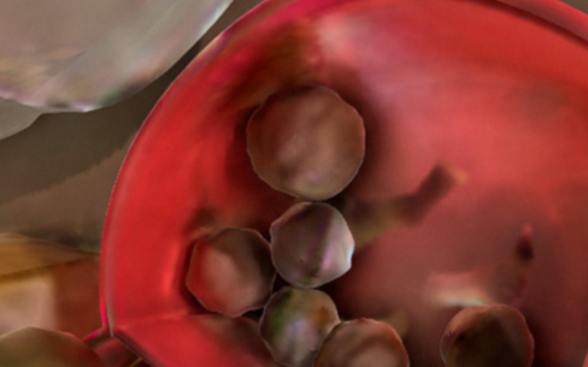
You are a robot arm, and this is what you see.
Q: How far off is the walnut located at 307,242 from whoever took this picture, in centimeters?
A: ~17 cm
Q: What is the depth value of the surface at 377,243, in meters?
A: ~0.18 m
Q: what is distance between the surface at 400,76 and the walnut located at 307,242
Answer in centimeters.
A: ~5 cm
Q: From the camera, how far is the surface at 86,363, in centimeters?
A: ~17 cm
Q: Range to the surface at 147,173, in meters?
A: ~0.17 m
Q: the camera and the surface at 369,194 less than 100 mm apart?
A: no
